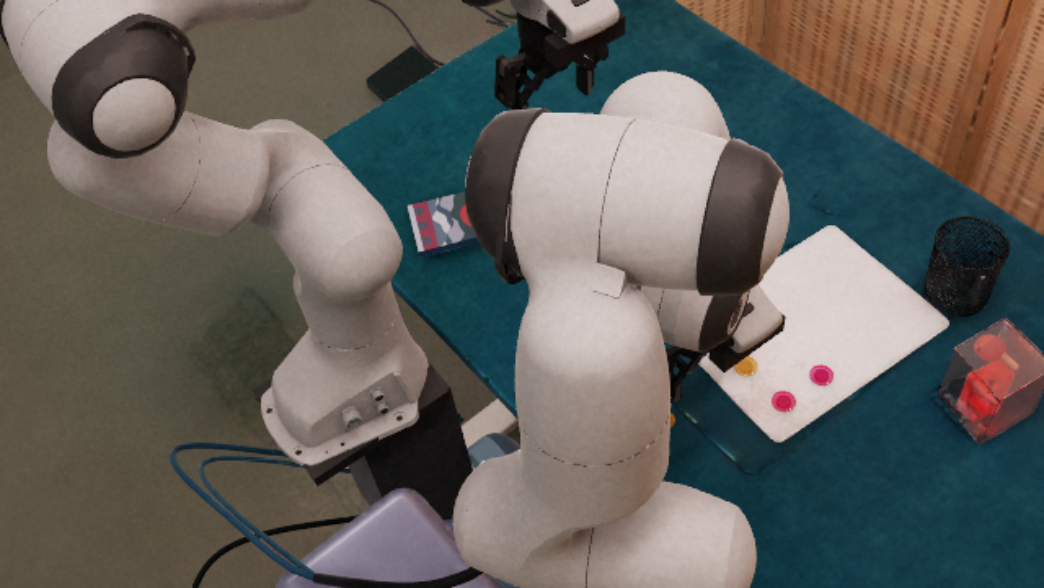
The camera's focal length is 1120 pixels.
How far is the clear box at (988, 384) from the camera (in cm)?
135.0
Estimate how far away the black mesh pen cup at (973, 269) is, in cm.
134.1
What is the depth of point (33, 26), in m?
0.893
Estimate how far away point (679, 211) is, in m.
0.696
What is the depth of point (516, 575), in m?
0.920
